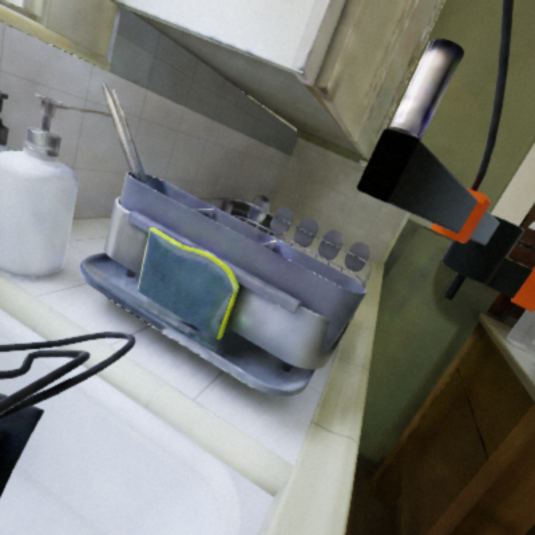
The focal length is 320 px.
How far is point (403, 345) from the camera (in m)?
1.37
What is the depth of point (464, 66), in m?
1.12
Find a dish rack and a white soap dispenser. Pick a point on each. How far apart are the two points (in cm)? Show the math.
Dish rack: pixel (277, 336), depth ≈ 32.9 cm
White soap dispenser: pixel (23, 213), depth ≈ 34.2 cm
Gap across the image ≈ 30.4 cm
Depth gap = 34.2 − 32.9 = 1.3 cm
Straight-line distance = √(gap across the image² + depth gap²) = √(30.4² + 1.3²) = 30.4 cm
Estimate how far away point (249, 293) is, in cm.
32.9
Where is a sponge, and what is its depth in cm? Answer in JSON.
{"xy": [206, 292], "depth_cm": 33.1}
